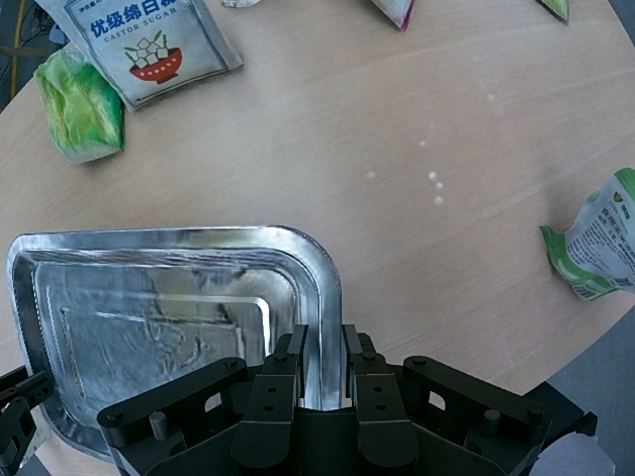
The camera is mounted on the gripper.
### Length of the straight line joining the surface at (614,241) and the surface at (389,131) (inches)?
9.3

### I'd like the distance from the camera to the surface at (614,241). Report lengths in inches.
7.0

### How far does the camera sit from the surface at (368,361) (inches)?
4.2

### Hey, which is nearer the camera, the surface at (490,401) or the surface at (188,138)?
surface at (490,401)

### Along the viewing direction, how far away is the surface at (371,232) (inches)?
11.2

### Tell me how far into the scene the surface at (389,131) sits, measured from the camera. Report lengths in inches.
10.9

### Along the viewing direction, how far away is the surface at (413,17) (inches)?
10.5

